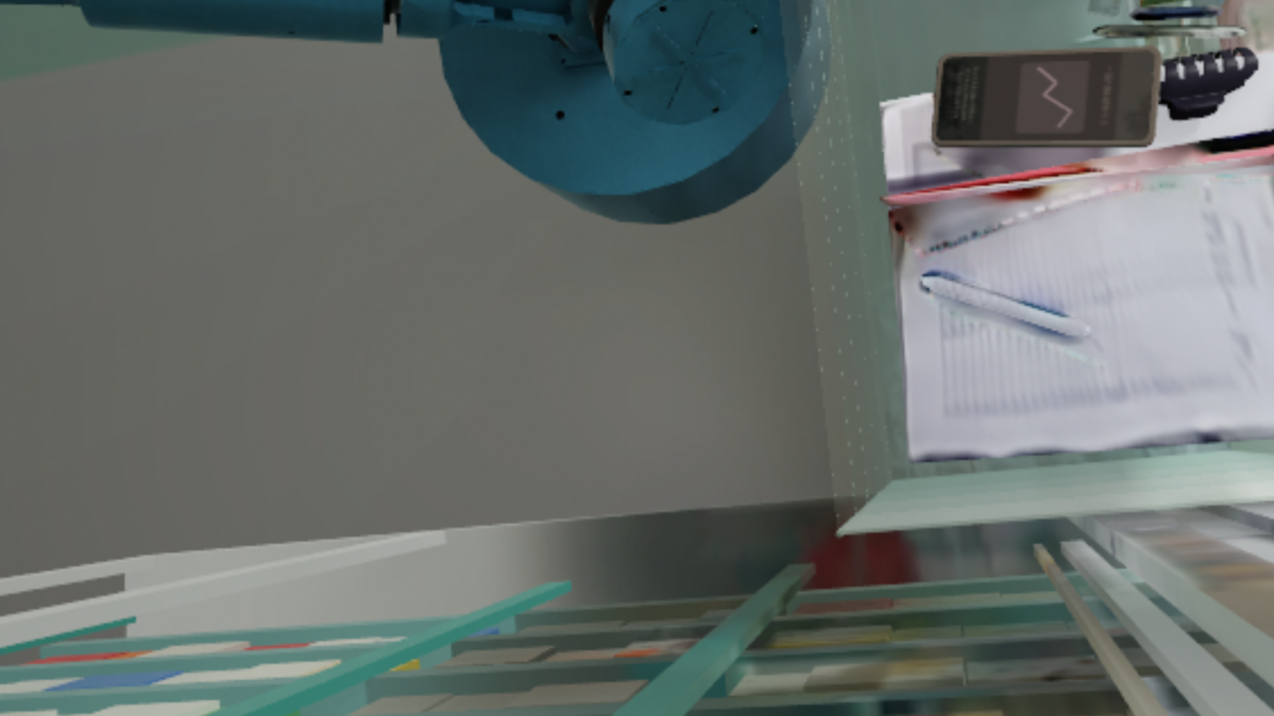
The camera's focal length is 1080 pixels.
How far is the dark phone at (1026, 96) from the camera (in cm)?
78.5
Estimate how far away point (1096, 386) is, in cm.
79.4
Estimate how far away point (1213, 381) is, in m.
0.78
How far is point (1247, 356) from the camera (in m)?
0.77
